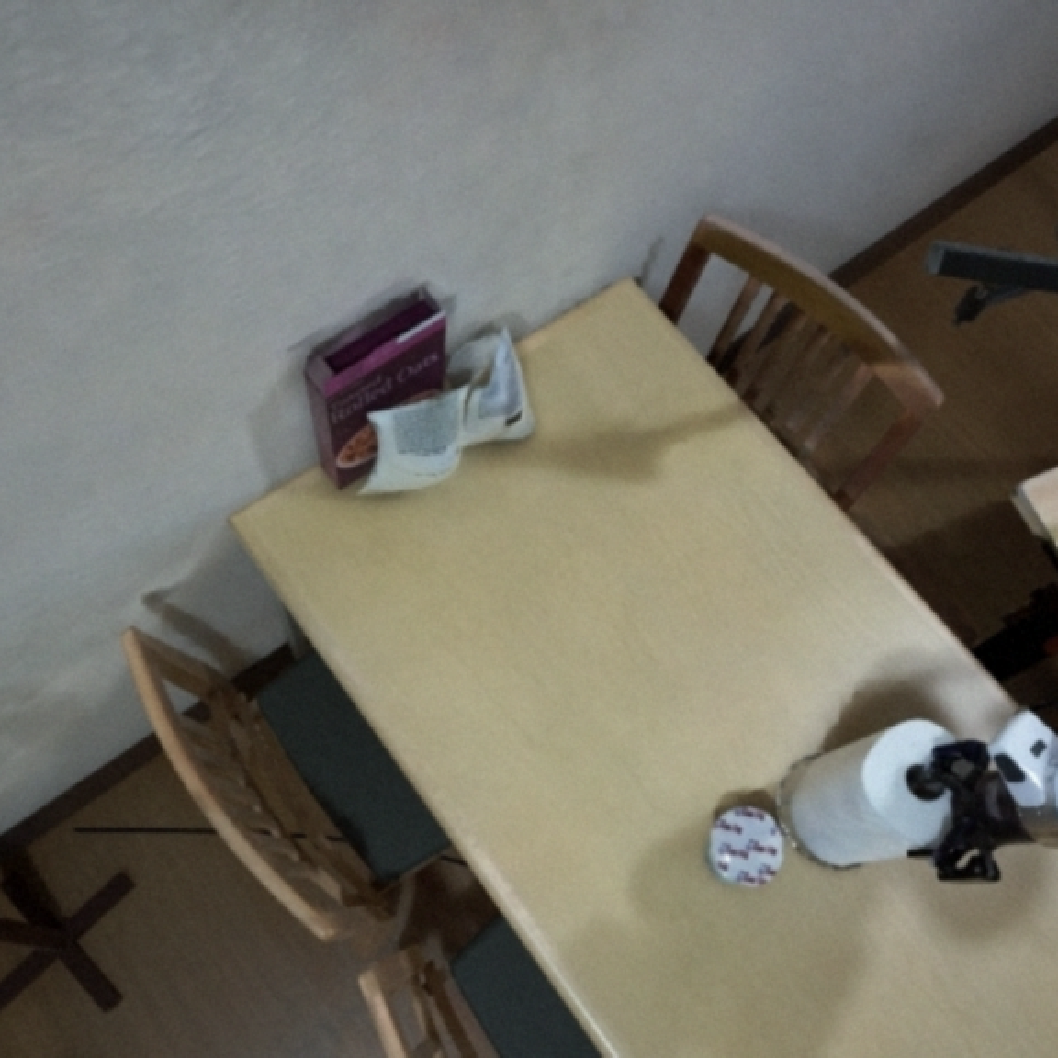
The true width of the small cup is 0.10 m.
From where the picture was taken, the small cup is about 1.41 m away.
Seen from the camera, the chair near (351,761) lies at a depth of 1.80 m.
